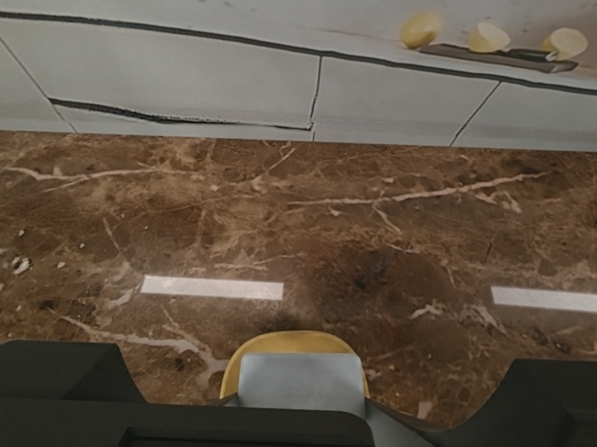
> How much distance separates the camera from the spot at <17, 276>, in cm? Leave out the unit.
26.3
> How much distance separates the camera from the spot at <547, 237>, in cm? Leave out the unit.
28.5
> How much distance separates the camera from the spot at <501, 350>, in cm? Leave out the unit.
23.5
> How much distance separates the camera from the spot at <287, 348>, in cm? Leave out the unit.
21.5
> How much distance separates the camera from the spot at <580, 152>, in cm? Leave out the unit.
34.0
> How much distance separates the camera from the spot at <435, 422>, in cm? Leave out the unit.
21.2
